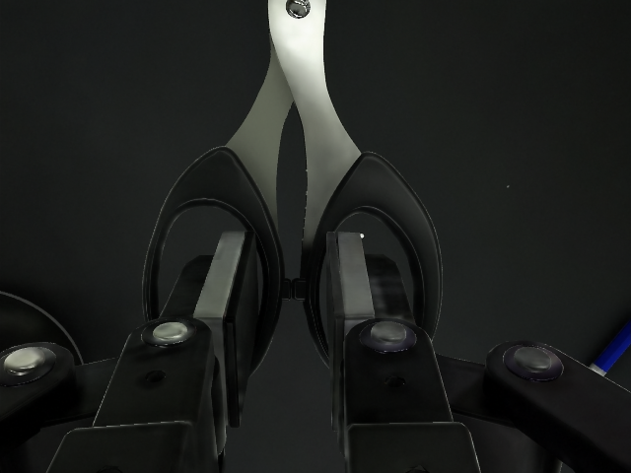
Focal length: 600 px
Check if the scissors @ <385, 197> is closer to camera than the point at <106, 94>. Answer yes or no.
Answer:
yes
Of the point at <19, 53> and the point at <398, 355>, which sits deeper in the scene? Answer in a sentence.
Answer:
Between the point at <19, 53> and the point at <398, 355>, the more distant from the lens is the point at <19, 53>.
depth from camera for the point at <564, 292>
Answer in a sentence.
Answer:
Seen from the camera, the point at <564, 292> lies at a depth of 11.0 inches.
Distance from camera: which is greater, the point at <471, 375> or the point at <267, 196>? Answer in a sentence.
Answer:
Of the point at <471, 375> and the point at <267, 196>, the one farther from the camera is the point at <267, 196>.
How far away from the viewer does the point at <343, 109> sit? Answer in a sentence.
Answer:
The z-distance from the camera to the point at <343, 109> is 9.7 inches.
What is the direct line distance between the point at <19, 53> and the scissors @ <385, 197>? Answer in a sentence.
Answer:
A string stretched from the point at <19, 53> to the scissors @ <385, 197> would measure 6.8 inches.
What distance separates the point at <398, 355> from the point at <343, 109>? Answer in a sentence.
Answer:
Taking depth into account, the point at <398, 355> and the point at <343, 109> are 7.1 inches apart.
